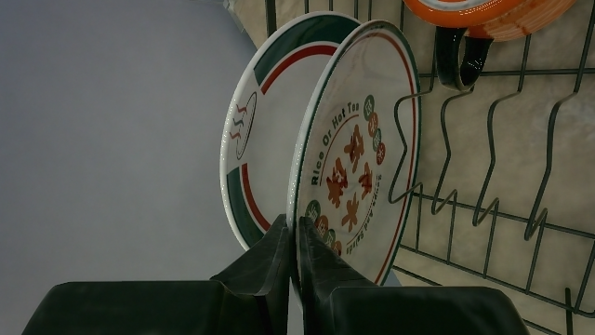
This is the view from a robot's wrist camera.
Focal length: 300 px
**Question:** Is the black wire dish rack at (533, 229) on the left or right of the gripper as seen in the photo?
[A] right
[B] left
**Answer:** [A] right

**Question:** Estimate the camera's range to the black wire dish rack at (533, 229).
[A] 32.8 centimetres
[B] 18.7 centimetres
**Answer:** [B] 18.7 centimetres

